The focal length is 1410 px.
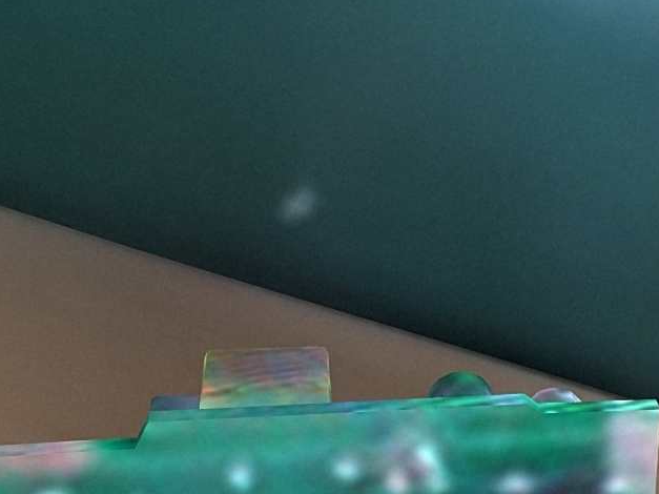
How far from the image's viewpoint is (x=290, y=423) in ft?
0.325

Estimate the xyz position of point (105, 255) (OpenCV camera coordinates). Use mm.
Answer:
(-34, 1, 215)

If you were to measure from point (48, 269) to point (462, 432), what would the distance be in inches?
4.52

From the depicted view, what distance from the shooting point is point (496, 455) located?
10.1 centimetres

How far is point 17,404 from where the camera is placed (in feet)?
0.545

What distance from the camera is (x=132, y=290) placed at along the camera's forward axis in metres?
0.207

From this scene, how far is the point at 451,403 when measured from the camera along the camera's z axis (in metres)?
0.100

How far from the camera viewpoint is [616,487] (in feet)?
0.335

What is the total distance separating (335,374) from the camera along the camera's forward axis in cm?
20.4

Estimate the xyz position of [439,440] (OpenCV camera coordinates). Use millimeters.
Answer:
(8, 14, 100)

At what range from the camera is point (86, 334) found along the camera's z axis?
0.619 feet

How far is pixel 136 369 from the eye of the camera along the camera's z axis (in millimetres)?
185

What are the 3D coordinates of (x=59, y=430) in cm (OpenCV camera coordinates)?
(-3.1, 2.1, 16.4)
